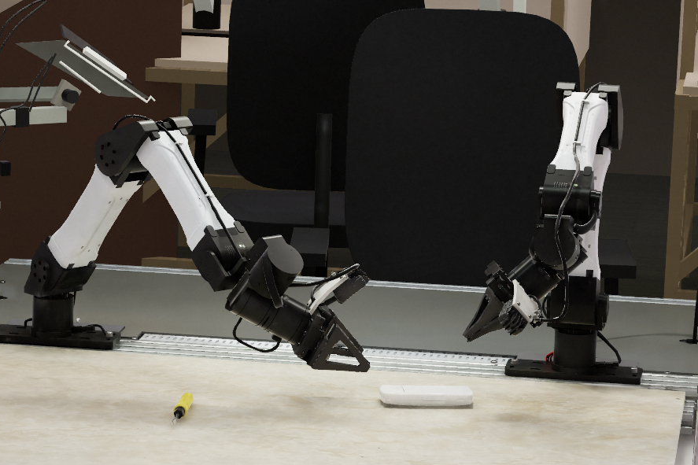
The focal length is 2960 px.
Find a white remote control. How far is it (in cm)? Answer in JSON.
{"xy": [452, 395], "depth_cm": 418.0}
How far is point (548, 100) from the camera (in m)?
5.851
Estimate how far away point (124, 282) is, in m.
4.942
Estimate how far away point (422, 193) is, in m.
5.869
